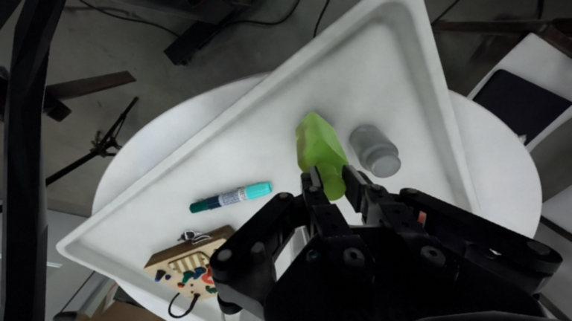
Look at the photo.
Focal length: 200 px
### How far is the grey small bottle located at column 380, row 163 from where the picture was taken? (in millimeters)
208 millimeters.

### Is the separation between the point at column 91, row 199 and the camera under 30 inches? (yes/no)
No.

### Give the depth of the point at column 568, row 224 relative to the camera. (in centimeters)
63.4 centimeters.

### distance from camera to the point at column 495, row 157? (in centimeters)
29.3 centimeters.

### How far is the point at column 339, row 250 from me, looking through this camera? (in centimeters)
6.9 centimeters.

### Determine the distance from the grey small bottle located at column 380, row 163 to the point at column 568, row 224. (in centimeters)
93.0 centimeters.

